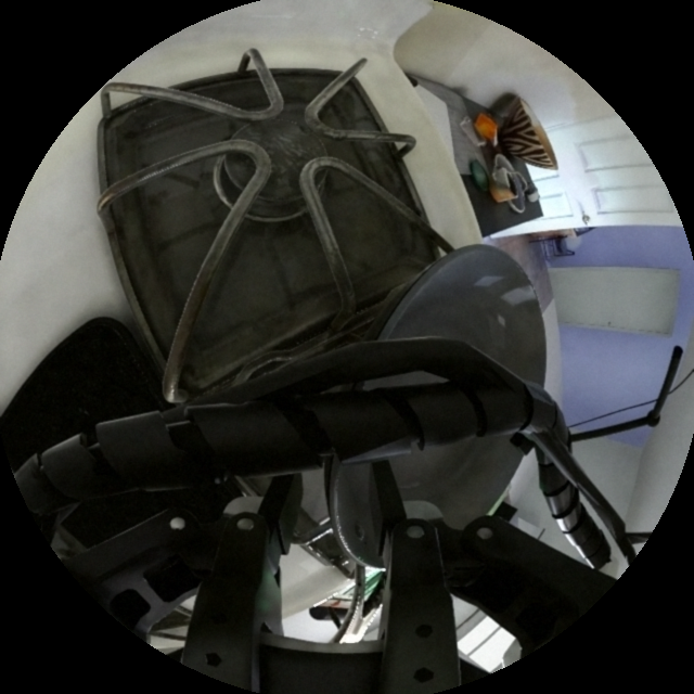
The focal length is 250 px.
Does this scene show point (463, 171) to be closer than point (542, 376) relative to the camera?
No

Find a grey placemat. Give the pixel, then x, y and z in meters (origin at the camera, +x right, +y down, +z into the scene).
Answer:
[459, 140], at (0.291, -0.536, 0.432)

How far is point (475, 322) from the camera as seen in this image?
0.166 m

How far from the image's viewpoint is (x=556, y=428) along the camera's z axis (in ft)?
0.137

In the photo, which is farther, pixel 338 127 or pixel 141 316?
pixel 338 127

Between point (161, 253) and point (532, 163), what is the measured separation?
1070mm

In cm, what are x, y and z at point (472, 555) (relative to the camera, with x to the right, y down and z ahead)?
(3.1, 5.2, 4.0)

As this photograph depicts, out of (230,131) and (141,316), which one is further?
(230,131)

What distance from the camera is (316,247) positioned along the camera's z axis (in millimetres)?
164

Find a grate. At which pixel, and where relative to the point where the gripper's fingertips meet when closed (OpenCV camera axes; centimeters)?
[313, 205], offset (-1.2, -12.3, 0.9)

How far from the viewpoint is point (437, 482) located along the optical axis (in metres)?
0.171

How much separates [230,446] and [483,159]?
82.1cm

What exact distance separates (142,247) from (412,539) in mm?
181

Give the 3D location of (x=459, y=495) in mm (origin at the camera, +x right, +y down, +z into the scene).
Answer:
(96, 127, 170)

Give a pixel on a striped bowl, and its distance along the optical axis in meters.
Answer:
(522, 130), 0.429 meters

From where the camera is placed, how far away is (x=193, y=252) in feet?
0.413

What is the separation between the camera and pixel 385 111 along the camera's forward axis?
0.155 meters

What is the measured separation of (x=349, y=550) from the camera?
0.266 ft

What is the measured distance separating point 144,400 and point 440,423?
0.139 meters

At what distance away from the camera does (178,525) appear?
41 mm
